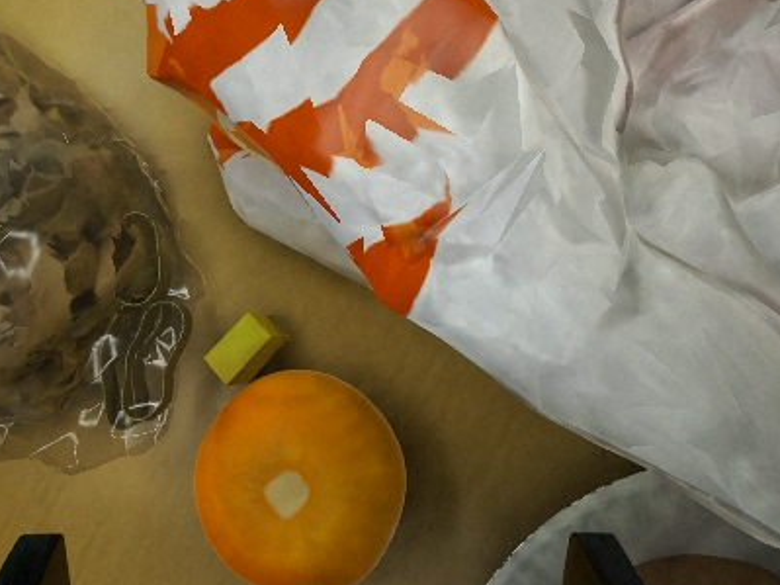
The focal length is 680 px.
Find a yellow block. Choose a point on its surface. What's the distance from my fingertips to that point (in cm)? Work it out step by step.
Where the fingertips would meet: pixel (313, 522), depth ≈ 13.1 cm
Yellow block: pixel (264, 343), depth ≈ 26.6 cm
Ahead = object depth - fingertip depth = 26.6 - 13.1 = 13.5 cm
Right of the fingertips ≈ -1.5 cm
Down from the fingertips ≈ -0.8 cm
Distance = sqrt(ahead^2 + right^2 + down^2) = sqrt(13.5^2 + (-1.5)^2 + (-0.8)^2) = 13.6 cm
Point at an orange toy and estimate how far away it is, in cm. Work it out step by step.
Location: (303, 523)
Edge pixels: (249, 584), (349, 384)
Apparent size = sqrt((349 - 249)^2 + (584 - 384)^2) = 224 px
True size ≈ 7.3 cm
Depth = focal length * true size / apparent size = 680 * 7.3 / 224 = 22.2 cm
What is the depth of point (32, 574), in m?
0.105
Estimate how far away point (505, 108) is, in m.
0.179
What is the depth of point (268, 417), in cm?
23.3
